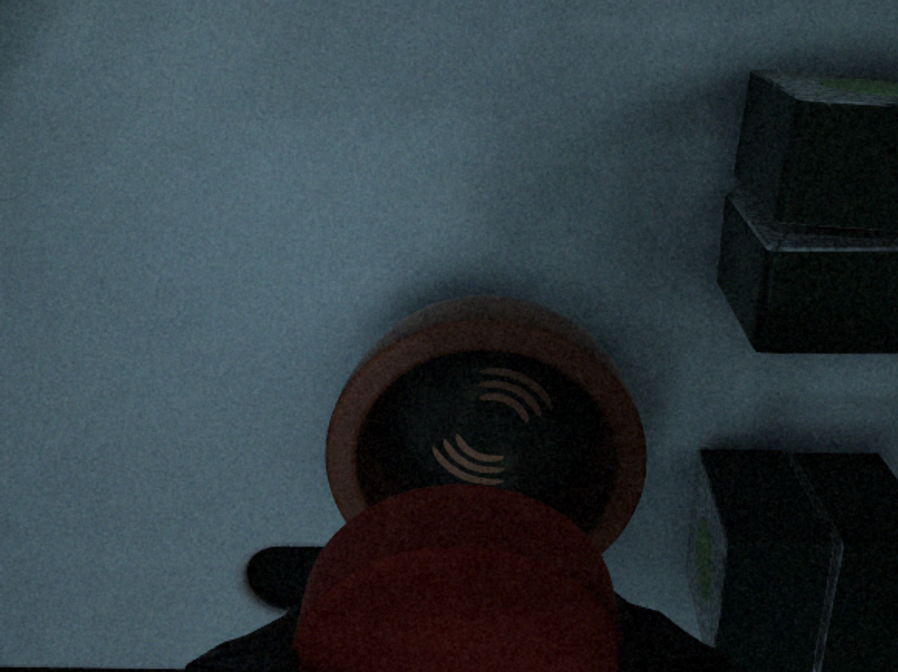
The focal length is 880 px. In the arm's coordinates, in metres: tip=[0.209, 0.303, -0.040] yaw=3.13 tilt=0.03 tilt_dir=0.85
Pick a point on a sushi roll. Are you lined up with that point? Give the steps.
Sushi roll: pixel (795, 156)
Where the gripper would land: (472, 438)
Offset right in the image ≈ 0.057 m
Offset up in the image ≈ 0.071 m
Image right, in the arm's axes = (cos(yaw), sin(yaw)) = (cos(3.13), sin(3.13)) = (-1.000, 0.012)
Image up, in the arm's axes = (-sin(yaw), cos(yaw)) = (-0.012, -1.000)
Move = offset right × image right + offset up × image up = 0.057 × (-1.000, 0.012) + 0.071 × (-0.012, -1.000) = (-0.058, -0.070) m
Target = tip + move = (0.209, 0.303) + (-0.058, -0.070) = (0.151, 0.233) m
Length of the move = √((-0.058)² + (-0.070)²) = 0.091 m
Lined up (within 0.02 m)? 0.091 ≥ 0.02, so no
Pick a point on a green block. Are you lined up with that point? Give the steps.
Green block: pixel (761, 526)
Where the gripper would land: (472, 438)
Offset right in the image ≈ 0.062 m
Offset up in the image ≈ -0.009 m
Image right, in the arm's axes = (cos(yaw), sin(yaw)) = (cos(3.13), sin(3.13)) = (-1.000, 0.012)
Image up, in the arm's axes = (-sin(yaw), cos(yaw)) = (-0.012, -1.000)
Move = offset right × image right + offset up × image up = 0.062 × (-1.000, 0.012) + (-0.009) × (-0.012, -1.000) = (-0.062, 0.010) m
Target = tip + move = (0.209, 0.303) + (-0.062, 0.010) = (0.147, 0.313) m
Length of the move = √((-0.062)² + 0.010²) = 0.063 m
Lined up (within 0.02 m)? 0.063 ≥ 0.02, so no
